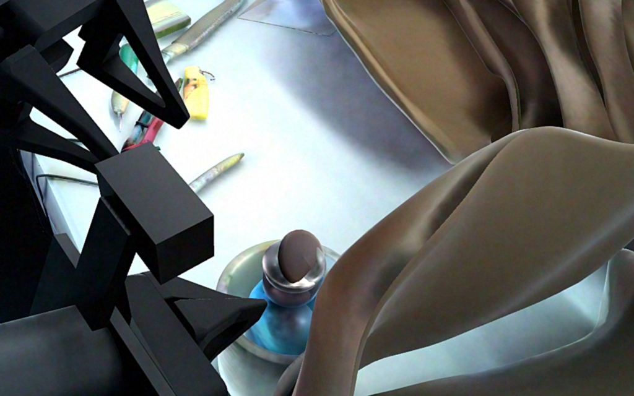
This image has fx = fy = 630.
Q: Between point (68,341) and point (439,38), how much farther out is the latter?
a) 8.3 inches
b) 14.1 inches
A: b
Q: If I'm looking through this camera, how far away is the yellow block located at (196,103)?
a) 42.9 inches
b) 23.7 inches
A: b
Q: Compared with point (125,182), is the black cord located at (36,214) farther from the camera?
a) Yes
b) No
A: a
